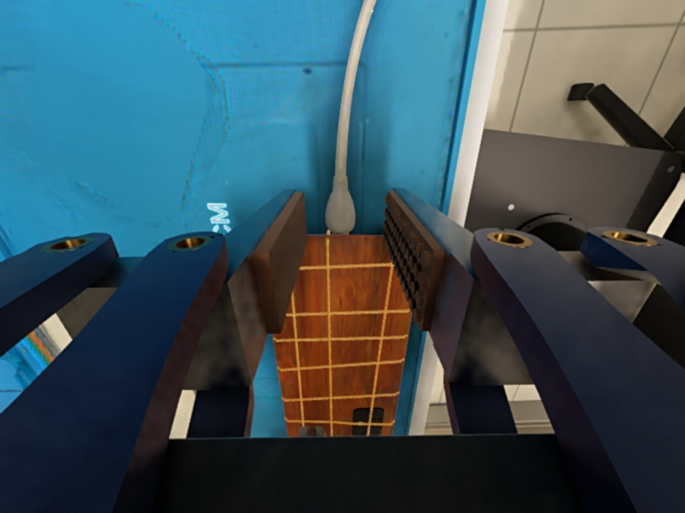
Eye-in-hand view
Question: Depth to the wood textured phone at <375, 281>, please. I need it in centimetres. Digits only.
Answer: 13.0

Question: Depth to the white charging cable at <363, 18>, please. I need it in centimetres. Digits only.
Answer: 9.1

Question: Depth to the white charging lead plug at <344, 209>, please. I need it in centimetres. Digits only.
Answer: 11.4

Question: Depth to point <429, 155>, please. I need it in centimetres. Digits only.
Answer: 11.5

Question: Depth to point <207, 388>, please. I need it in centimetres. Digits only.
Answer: 4.7

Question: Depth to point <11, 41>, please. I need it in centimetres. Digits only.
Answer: 9.7

